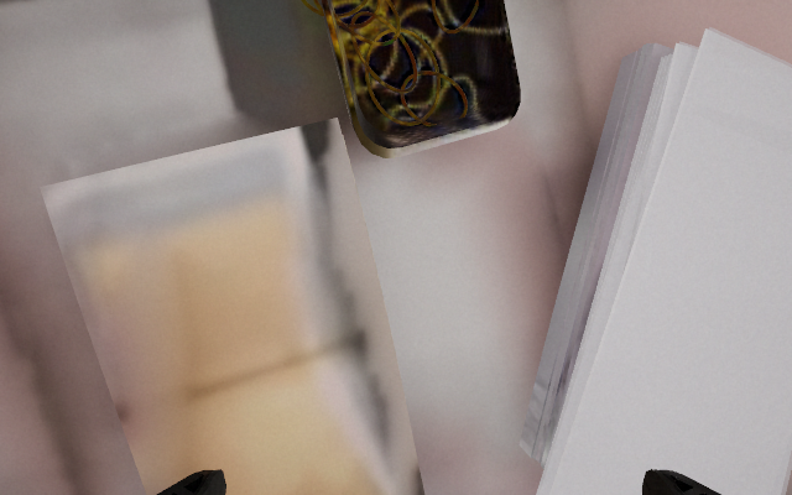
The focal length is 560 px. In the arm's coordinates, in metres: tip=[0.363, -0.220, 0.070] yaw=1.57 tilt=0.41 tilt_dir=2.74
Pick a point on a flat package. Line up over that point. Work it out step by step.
Flat package: pixel (666, 111)
Where the gripper would land: (396, 368)
Offset right in the picture ≈ 0.097 m
Offset up in the picture ≈ 0.089 m
Picture right, in the arm's axes = (cos(yaw), sin(yaw)) = (cos(1.57), sin(1.57)) = (0.001, 1.000)
Picture up, in the arm's axes = (-sin(yaw), cos(yaw)) = (-1.000, 0.001)
Move = offset right · picture right + offset up · picture up = 0.097 · (0.001, 1.000) + 0.089 · (-1.000, 0.001) = (-0.089, 0.097) m
New position = tip + move = (0.363, -0.220) + (-0.089, 0.097) = (0.274, -0.123) m
Distance to move = √((-0.089)² + 0.097²) = 0.132 m
Already lined up (within 0.02 m)? 0.132 ≥ 0.02, so no
